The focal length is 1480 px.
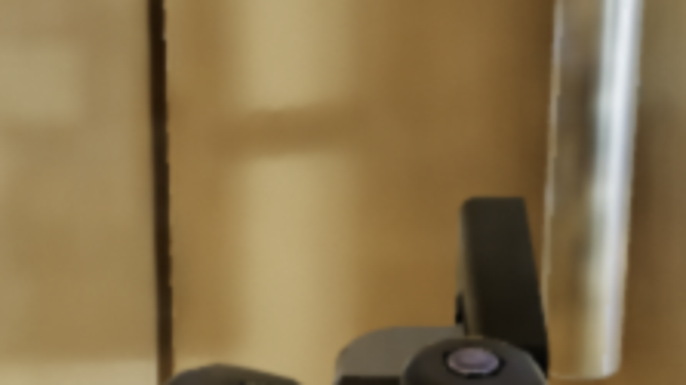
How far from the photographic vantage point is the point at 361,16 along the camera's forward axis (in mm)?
231

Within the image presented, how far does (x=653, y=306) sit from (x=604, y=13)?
2.22 inches

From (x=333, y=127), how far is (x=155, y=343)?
53mm

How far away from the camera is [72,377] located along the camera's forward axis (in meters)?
0.265

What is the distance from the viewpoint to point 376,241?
0.238 metres

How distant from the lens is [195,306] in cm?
25.2

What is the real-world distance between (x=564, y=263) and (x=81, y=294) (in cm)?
9.8

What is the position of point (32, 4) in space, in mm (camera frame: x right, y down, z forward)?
(-51, -31, 251)

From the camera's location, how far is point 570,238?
19.7 cm

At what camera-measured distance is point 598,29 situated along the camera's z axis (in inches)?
7.47

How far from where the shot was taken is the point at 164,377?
26.1cm

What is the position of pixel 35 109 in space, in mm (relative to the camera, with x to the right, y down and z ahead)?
(-52, -14, 255)

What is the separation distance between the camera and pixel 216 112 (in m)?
0.242

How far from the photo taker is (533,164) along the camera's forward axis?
0.227 m

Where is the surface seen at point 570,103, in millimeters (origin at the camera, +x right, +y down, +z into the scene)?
(30, -12, 194)
